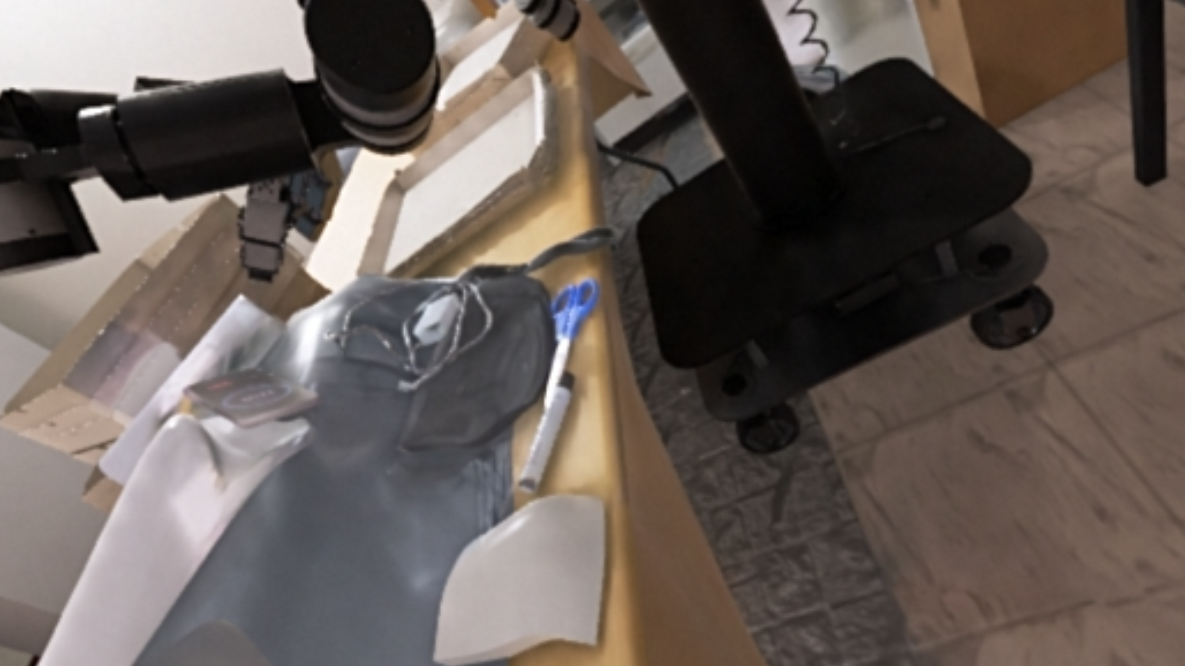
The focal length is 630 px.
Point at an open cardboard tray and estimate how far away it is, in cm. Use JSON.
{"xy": [93, 362], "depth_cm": 74.6}
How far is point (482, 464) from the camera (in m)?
0.595
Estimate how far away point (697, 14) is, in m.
0.885
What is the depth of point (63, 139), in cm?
45.7
